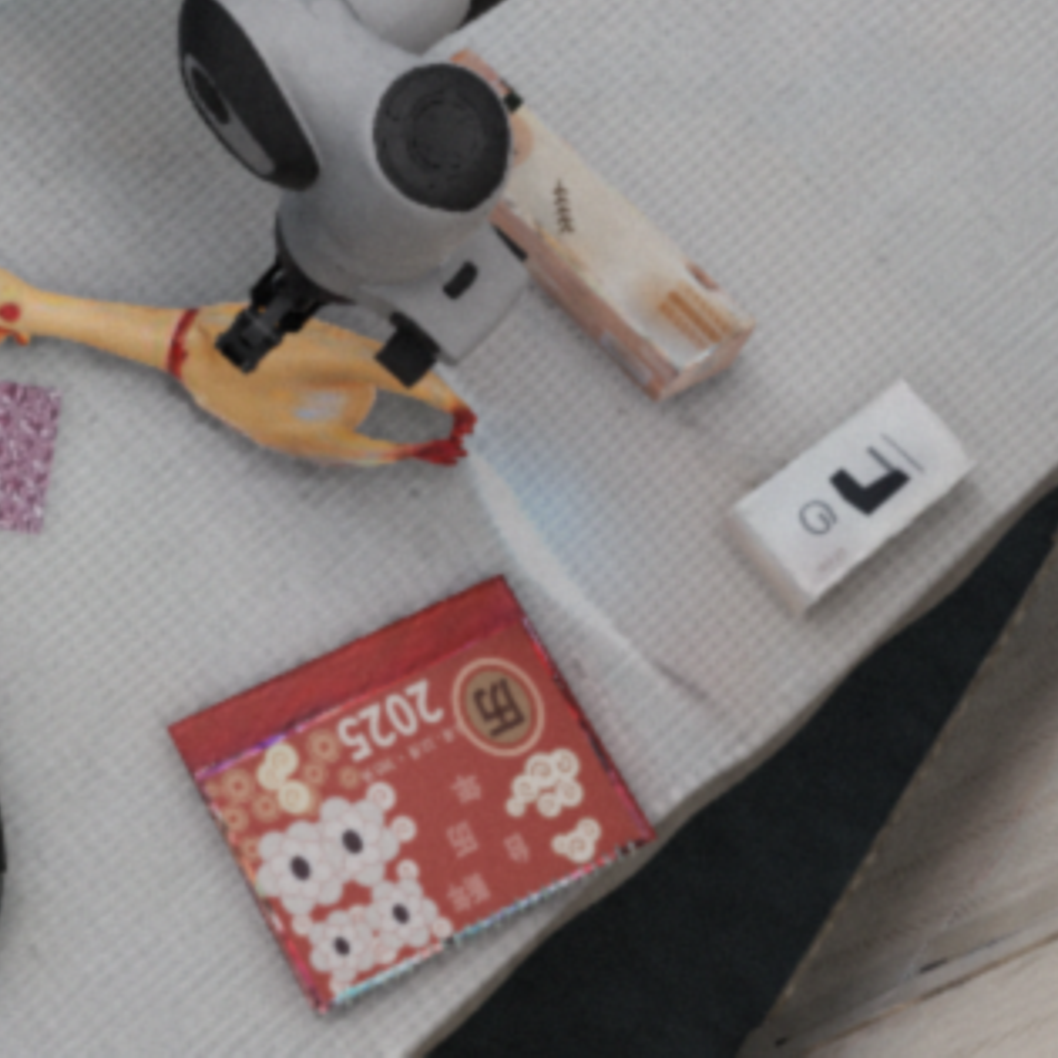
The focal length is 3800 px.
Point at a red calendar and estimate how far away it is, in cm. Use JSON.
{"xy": [327, 764], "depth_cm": 219.6}
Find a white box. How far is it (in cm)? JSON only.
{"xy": [838, 502], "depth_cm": 222.6}
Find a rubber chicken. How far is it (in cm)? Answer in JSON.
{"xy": [327, 364], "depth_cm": 219.6}
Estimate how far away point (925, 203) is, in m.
2.334
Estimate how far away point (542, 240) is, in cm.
221.6
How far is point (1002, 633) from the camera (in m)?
2.965
